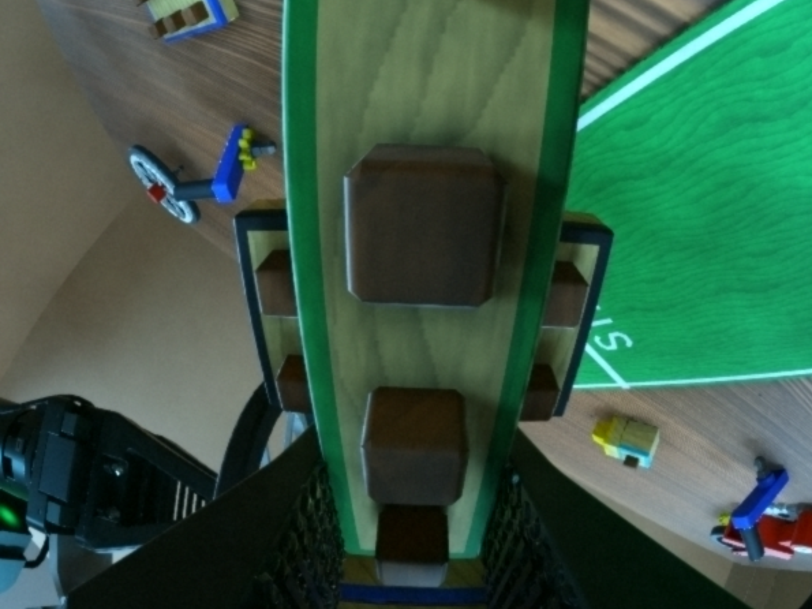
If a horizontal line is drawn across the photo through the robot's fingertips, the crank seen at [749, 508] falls below it.
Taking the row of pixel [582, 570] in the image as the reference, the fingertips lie above it.
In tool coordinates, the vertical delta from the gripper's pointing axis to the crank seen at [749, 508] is 19 cm down.
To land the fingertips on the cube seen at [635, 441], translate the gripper 19 cm to the right, 20 cm down and 16 cm forward.
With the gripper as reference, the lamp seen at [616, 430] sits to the right.
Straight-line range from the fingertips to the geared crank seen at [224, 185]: 26 cm.
